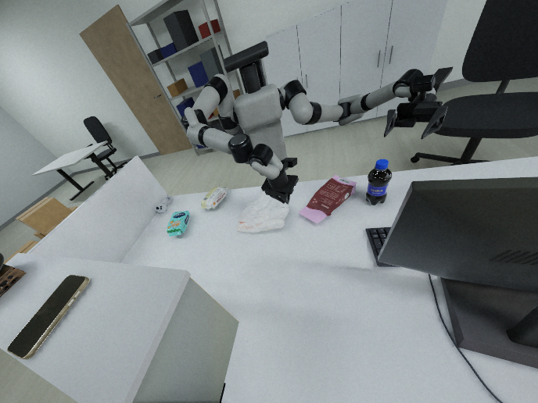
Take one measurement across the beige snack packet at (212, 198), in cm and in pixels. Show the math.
Physical span: about 14.2 cm
Edge pixels: (204, 208), (223, 187)
Span in the image = sqrt((223 - 204)^2 + (208 - 187)^2) = 28 px
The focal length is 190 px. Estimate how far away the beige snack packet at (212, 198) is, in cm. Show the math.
Distance from the camera = focal length * physical span / span in the image = 190 * 14.2 / 28 = 96.4 cm
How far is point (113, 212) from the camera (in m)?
0.882
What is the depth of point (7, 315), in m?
0.415
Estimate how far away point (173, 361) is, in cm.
31.3
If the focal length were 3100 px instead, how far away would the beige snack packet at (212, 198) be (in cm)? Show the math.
Distance from the camera = focal length * physical span / span in the image = 3100 * 14.2 / 28 = 1572.1 cm
